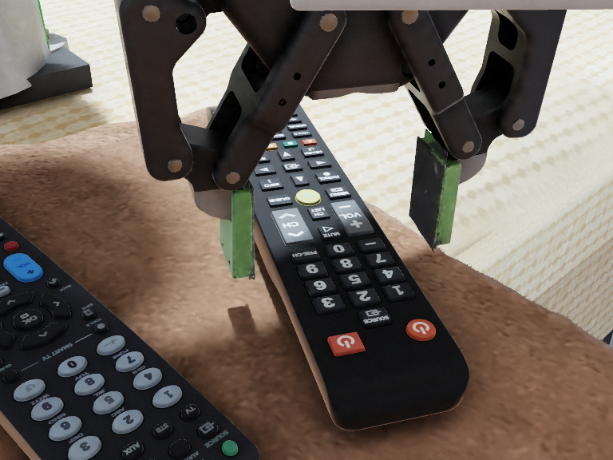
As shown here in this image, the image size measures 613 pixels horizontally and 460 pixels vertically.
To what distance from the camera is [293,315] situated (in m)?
0.265

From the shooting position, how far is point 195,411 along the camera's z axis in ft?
0.755

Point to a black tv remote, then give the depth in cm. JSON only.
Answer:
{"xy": [326, 299], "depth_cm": 26.4}

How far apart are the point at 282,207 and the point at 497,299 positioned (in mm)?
93

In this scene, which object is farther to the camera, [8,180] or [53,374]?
[8,180]

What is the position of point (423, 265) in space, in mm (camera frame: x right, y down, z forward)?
(48, 15, 319)

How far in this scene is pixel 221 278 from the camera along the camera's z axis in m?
0.310

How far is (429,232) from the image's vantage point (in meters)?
0.293

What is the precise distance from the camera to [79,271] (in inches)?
12.26

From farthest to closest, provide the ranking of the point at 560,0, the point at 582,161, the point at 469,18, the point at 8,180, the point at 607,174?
the point at 469,18, the point at 607,174, the point at 582,161, the point at 8,180, the point at 560,0

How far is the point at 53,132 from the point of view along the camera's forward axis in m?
0.570

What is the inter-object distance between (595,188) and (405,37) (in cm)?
50.1

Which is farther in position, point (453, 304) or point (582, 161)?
point (582, 161)

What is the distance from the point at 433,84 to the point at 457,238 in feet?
0.990

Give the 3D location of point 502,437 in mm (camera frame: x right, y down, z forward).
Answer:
(62, 65, 243)

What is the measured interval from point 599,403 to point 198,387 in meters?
0.133

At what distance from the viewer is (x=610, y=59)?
2.479 ft

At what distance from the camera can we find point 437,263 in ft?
1.051
